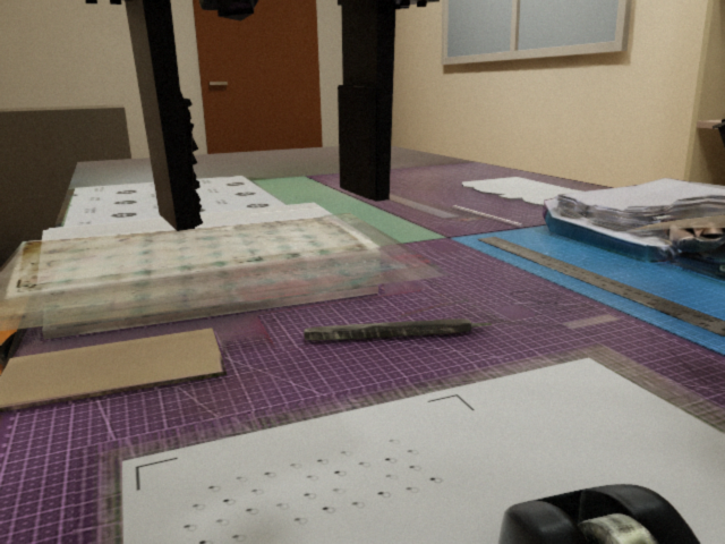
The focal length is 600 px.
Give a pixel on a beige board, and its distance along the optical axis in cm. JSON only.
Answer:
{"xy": [43, 385], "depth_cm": 38.6}

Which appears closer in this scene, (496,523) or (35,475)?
(496,523)

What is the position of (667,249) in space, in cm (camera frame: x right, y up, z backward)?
(31.4, 2.3, -62.0)

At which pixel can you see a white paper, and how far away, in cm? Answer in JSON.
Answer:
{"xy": [315, 209], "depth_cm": 71.9}

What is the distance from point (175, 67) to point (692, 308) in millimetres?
459

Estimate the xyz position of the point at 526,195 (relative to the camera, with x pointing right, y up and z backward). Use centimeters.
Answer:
(26.7, 12.5, -98.4)

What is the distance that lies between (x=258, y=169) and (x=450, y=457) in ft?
3.919

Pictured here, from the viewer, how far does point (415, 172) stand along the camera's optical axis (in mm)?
1285

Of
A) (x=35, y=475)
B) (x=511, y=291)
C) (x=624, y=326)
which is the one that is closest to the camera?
(x=35, y=475)

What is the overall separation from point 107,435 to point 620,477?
269 millimetres

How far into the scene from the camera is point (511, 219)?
2.736 ft

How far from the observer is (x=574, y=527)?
19.2cm

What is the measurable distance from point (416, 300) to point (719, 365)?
23.4 centimetres

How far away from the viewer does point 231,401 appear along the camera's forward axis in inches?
14.50

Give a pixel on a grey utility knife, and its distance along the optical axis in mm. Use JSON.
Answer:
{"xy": [381, 328], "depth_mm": 451}

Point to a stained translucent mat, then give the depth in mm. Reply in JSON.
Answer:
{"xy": [163, 269], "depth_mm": 492}

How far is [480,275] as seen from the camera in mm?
595

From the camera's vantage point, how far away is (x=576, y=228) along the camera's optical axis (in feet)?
2.326

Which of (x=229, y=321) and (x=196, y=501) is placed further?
(x=229, y=321)

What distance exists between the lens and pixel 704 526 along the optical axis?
10.02 inches

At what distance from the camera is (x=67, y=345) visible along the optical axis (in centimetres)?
45.6
